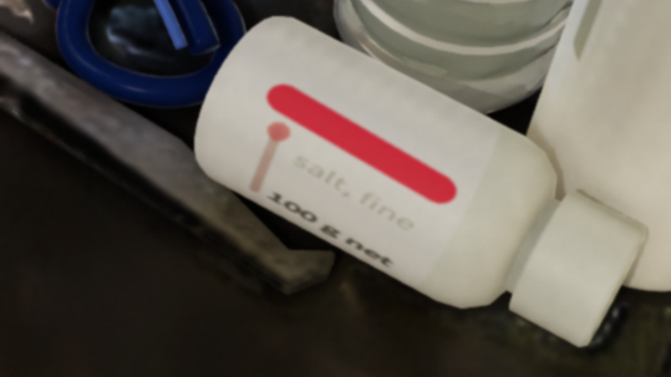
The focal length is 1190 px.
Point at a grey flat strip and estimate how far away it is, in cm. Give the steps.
Location: (120, 147)
Edge pixels: (136, 196), (175, 136)
Apparent size = sqrt((175 - 136)**2 + (196 - 136)**2) = 72 px
Physical size ~ 1.8 cm
Distance from the camera = focal length * physical size / apparent size = 1190 * 1.8 / 72 = 29.8 cm
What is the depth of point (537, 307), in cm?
26.4
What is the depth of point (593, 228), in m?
0.261
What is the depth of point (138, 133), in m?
0.294
